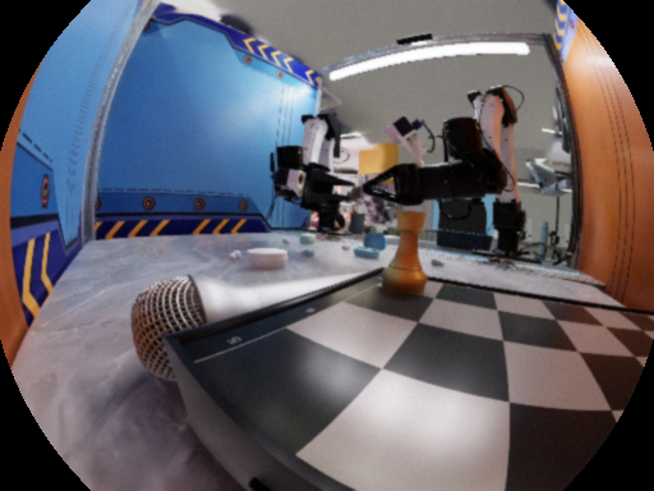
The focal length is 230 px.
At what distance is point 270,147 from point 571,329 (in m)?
1.09

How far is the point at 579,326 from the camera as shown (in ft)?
0.19

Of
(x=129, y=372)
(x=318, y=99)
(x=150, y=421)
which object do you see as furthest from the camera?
(x=318, y=99)

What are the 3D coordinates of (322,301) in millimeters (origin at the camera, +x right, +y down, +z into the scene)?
(-2, 25, 103)

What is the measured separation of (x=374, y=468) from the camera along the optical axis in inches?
0.97

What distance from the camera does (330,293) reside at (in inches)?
4.44

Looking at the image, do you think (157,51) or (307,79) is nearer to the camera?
(157,51)

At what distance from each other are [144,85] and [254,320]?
0.92 metres

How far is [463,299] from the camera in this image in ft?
0.36

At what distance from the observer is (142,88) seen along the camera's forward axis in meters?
0.49

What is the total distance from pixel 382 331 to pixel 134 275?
29.9 cm

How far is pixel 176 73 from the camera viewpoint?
0.56m

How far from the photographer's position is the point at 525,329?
68mm

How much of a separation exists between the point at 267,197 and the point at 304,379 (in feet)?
3.36

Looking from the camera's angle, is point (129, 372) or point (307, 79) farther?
point (307, 79)

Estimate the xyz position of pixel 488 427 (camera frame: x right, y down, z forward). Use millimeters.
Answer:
(32, 36, 29)

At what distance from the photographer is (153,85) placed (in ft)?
1.69

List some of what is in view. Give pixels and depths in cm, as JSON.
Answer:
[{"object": "light blue charging case", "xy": [377, 244], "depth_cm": 50.2}, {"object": "white charging case", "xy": [272, 261], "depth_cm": 31.5}]
